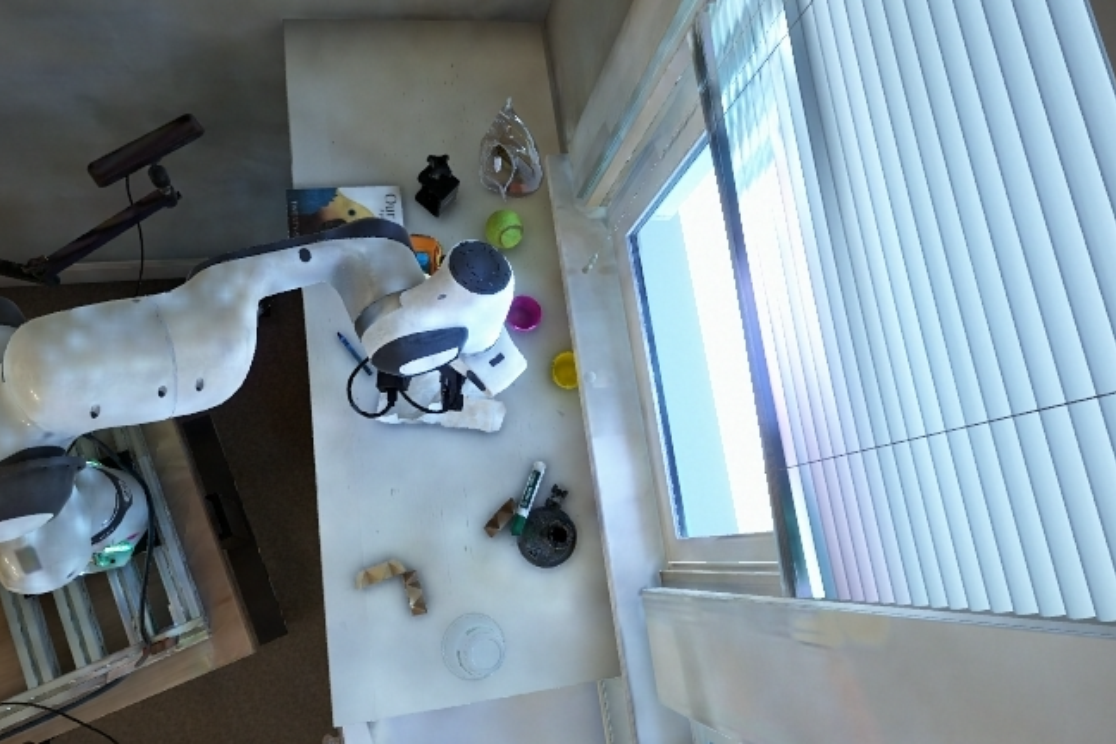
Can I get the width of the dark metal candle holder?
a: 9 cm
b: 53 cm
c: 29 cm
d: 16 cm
a
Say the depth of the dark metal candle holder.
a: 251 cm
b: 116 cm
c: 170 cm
b
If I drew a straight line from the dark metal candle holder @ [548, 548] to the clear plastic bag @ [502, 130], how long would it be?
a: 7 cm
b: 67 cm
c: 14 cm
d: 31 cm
b
